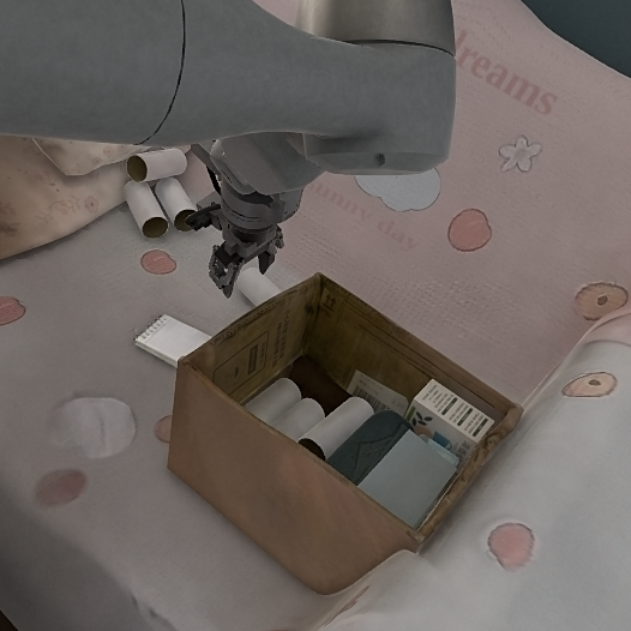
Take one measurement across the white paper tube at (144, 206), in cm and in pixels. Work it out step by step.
Actual span ≈ 10.6 cm
Edges: (131, 180), (159, 236)
Span in the image = sqrt((159 - 131)^2 + (236 - 180)^2) = 63 px
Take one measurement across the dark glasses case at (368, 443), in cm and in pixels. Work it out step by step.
Actual span ≈ 4.4 cm
Edges: (356, 430), (382, 458)
Span in the image = sqrt((382 - 356)^2 + (458 - 430)^2) = 38 px
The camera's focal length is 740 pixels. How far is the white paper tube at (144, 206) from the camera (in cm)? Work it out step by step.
Distance from the camera = focal length * actual span / span in the image = 740 * 10.6 / 63 = 124.5 cm
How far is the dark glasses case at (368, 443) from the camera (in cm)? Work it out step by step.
Distance from the camera = focal length * actual span / span in the image = 740 * 4.4 / 38 = 85.7 cm
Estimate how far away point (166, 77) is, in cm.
30.1
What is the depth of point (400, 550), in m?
0.692
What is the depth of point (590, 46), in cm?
113.4
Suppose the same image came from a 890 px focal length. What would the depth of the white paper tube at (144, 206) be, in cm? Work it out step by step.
Distance from the camera = focal length * actual span / span in the image = 890 * 10.6 / 63 = 149.7 cm
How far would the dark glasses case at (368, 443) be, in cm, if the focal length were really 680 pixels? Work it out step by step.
Distance from the camera = focal length * actual span / span in the image = 680 * 4.4 / 38 = 78.7 cm
